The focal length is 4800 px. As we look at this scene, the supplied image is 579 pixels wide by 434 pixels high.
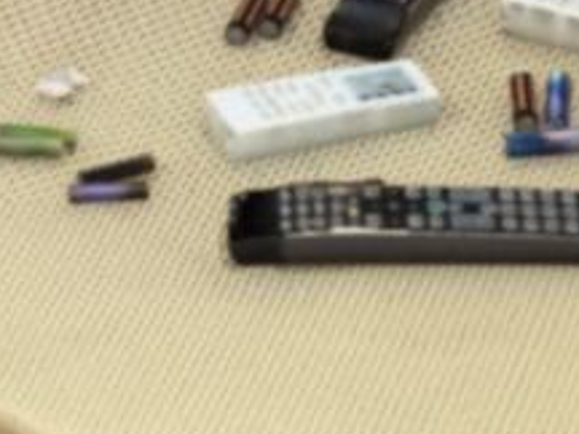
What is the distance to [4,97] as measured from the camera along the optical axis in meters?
2.650

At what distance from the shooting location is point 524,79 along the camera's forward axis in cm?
264.7

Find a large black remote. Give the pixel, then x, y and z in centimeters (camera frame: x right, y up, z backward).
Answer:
(296, 239), at (0.3, -1.2, -249.3)

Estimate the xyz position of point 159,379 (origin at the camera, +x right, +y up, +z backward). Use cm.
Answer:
(-6.6, -8.2, -242.1)

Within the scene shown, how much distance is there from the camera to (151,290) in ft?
8.166

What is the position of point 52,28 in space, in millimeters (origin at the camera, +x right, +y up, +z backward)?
(-134, 107, -2715)

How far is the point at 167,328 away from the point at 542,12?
351 mm

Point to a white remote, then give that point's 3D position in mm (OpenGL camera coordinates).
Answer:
(264,108), at (-14, 59, -2601)

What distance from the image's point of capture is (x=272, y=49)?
8.851ft

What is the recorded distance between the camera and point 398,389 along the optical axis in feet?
7.930

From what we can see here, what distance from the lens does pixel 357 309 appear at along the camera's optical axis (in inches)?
97.50

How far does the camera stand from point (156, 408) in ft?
7.871

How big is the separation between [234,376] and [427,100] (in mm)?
262

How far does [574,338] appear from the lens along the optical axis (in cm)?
245.8
